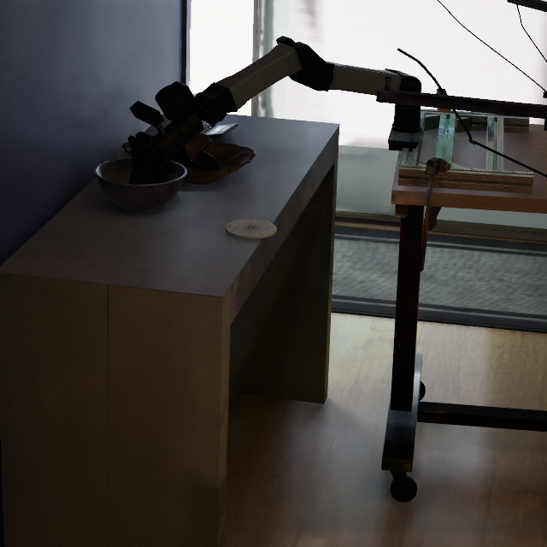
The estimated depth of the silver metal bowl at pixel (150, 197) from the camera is 342 cm.
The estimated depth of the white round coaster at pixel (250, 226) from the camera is 339 cm.
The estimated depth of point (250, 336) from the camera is 434 cm.
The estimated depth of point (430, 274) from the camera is 525 cm.
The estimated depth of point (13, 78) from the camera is 315 cm.
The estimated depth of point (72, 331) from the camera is 314 cm.
